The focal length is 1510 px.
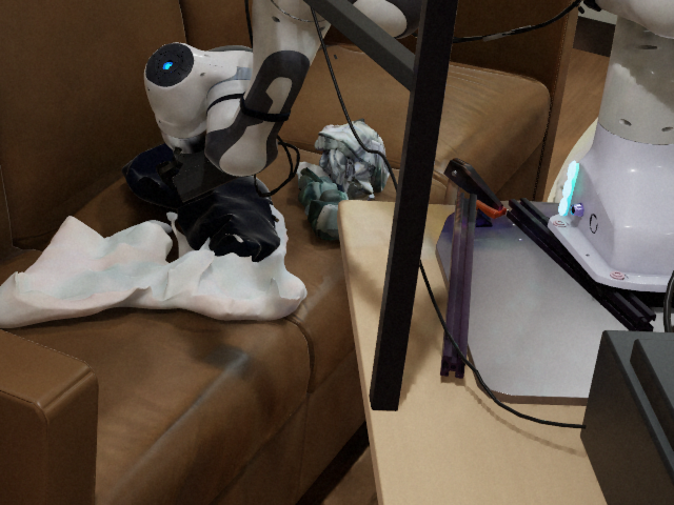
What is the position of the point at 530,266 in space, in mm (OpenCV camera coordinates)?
(234, 17, 1831)

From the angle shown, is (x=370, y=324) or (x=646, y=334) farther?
(x=370, y=324)

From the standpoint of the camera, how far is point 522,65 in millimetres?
3207

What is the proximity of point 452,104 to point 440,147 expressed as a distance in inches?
7.44

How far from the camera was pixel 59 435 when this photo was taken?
5.256 feet

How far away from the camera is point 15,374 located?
63.34 inches

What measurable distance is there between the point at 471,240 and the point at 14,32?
3.057ft

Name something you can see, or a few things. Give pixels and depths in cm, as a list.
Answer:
- white garment [82,271]: 225.2 cm
- teal cloth [322,194]: 248.1 cm

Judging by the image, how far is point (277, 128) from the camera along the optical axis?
2.017m

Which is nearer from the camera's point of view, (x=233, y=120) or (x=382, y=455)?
(x=382, y=455)

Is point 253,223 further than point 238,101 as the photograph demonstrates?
Yes

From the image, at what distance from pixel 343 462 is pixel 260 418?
23.29 inches

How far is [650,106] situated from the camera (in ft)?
5.685

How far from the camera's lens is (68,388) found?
5.289 ft

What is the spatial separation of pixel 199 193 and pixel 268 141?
0.633 feet

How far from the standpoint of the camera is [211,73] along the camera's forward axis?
2.065 metres

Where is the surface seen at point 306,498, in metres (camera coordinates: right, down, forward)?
(-0.051, 0.420, 2.586)

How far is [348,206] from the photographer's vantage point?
76.69 inches
